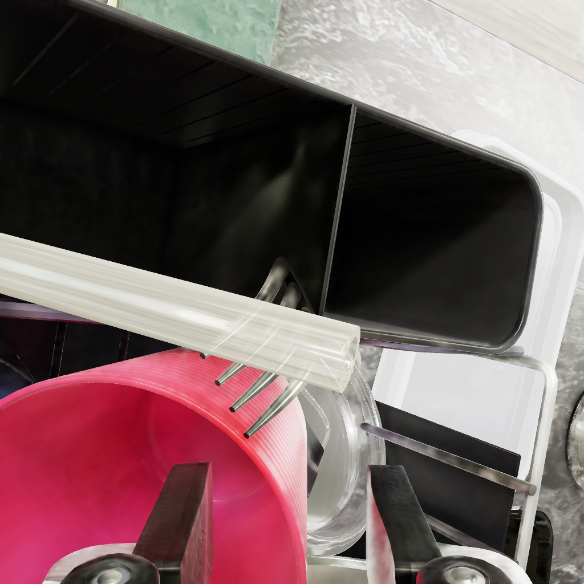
Tell which is farther away: the drinking straw located at [151, 306] or the spot at [5, 582].
(a) the spot at [5, 582]
(b) the drinking straw located at [151, 306]
a
Tell which is farther away: the fork located at [286, 272] or the spot at [414, 142].
(a) the spot at [414, 142]
(b) the fork located at [286, 272]
a
Tell which is farther away: the spot at [328, 93] or the spot at [519, 203].
(a) the spot at [519, 203]
(b) the spot at [328, 93]
a
